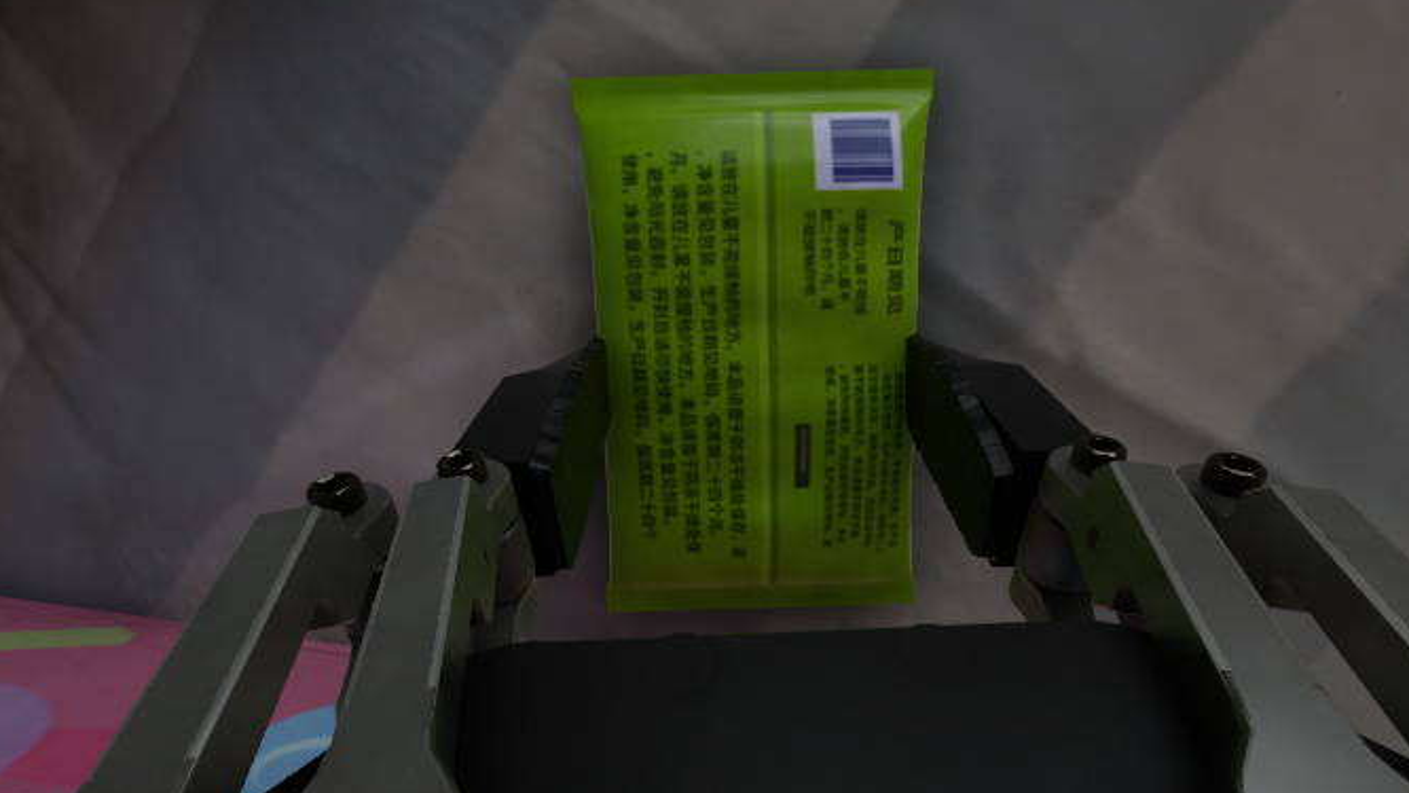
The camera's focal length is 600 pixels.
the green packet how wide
59 mm
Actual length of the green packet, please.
109 mm
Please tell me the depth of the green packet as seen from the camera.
114 mm
